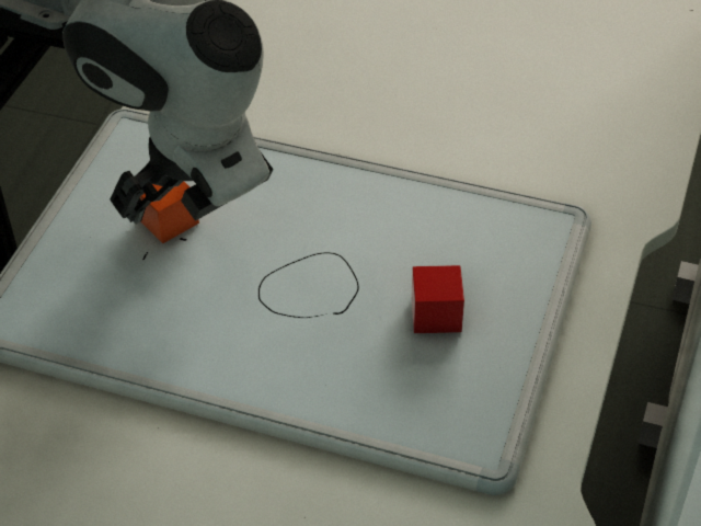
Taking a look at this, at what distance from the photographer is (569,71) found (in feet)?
5.632

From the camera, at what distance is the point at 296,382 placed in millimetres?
1365

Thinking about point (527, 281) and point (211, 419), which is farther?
point (527, 281)

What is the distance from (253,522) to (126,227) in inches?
15.99

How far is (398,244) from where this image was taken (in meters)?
1.494

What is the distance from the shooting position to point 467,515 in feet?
4.181

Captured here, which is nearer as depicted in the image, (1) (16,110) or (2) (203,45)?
(2) (203,45)

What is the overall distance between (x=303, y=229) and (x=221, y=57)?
369mm

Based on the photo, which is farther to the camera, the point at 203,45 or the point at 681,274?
the point at 681,274

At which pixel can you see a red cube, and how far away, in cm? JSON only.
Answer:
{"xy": [435, 310], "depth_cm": 137.9}

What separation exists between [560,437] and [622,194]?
358mm

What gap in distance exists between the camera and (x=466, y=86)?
5.576ft

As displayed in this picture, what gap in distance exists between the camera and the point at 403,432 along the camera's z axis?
4.339 feet

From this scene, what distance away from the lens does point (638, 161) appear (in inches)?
63.10

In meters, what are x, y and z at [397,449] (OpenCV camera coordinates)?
(0.045, 0.180, 1.306)

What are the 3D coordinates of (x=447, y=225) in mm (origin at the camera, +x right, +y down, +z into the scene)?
(108, -42, 1514)

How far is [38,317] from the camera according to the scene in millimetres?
1427

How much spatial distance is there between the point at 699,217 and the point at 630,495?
65.0 cm
